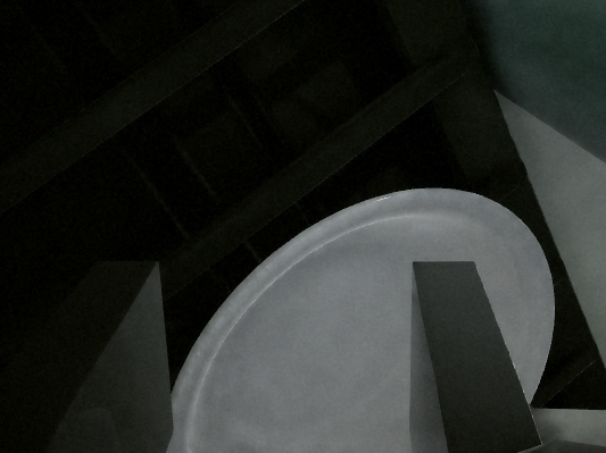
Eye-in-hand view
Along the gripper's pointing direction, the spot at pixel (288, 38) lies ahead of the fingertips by 19.3 centimeters.
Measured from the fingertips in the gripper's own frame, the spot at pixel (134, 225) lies 7.0 centimeters to the left, 5.7 centimeters down and 20.3 centimeters forward.
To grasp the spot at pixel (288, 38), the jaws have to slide left.
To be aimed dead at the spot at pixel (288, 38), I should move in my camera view up.
